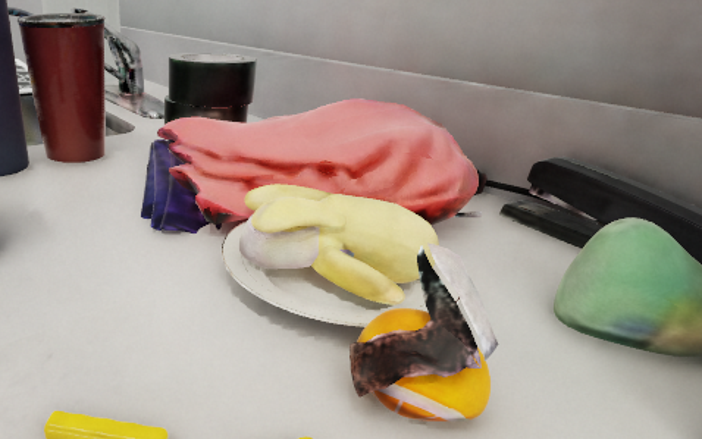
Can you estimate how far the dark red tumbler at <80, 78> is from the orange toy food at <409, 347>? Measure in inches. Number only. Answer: 16.6
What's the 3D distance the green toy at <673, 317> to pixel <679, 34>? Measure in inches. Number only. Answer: 10.1
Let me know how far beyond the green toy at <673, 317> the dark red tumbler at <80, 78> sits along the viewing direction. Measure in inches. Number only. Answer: 4.5
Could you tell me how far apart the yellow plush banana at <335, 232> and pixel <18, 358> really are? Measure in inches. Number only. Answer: 7.9
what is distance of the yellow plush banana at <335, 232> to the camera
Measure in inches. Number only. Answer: 12.1
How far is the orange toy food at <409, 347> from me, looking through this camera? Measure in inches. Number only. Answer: 8.8
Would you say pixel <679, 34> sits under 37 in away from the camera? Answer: yes
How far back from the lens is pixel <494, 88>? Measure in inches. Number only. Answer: 21.8
